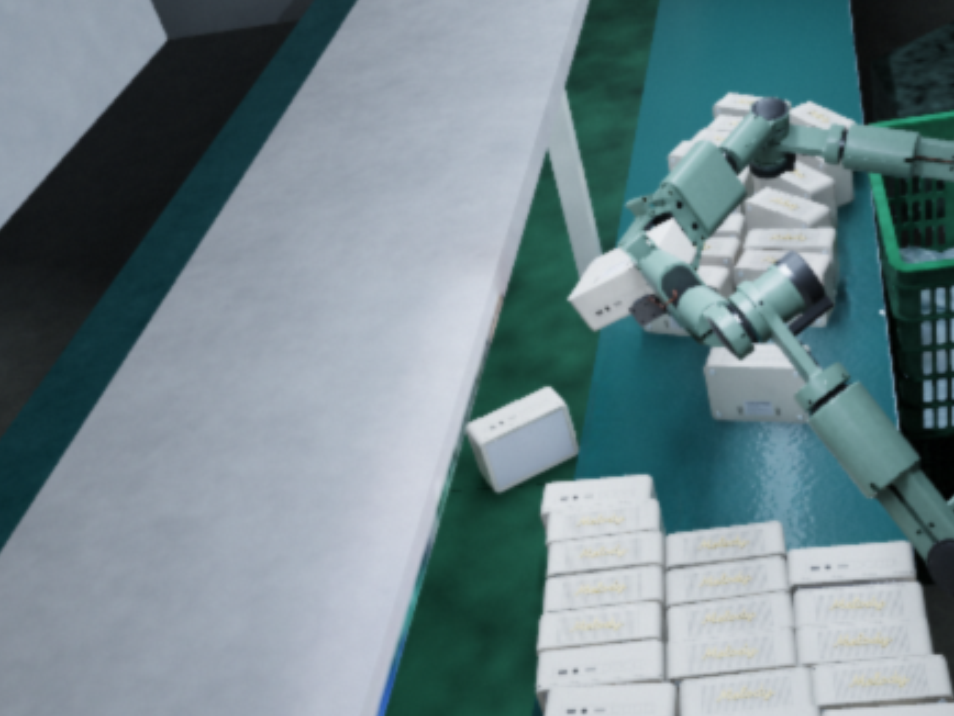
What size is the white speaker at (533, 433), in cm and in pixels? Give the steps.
Physical size ~ 14.6 cm
Edges: (477, 461), (569, 417)
Size in the image = sqrt((569 - 477)**2 + (461 - 417)**2) = 102 px
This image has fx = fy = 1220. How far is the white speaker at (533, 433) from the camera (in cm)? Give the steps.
Depth = focal length * physical size / size in the image = 1220 * 14.6 / 102 = 174.6 cm
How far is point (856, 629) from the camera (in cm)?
129.4
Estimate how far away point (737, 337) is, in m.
1.148
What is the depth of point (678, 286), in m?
1.292
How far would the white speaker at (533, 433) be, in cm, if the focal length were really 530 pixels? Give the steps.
Depth = focal length * physical size / size in the image = 530 * 14.6 / 102 = 75.9 cm
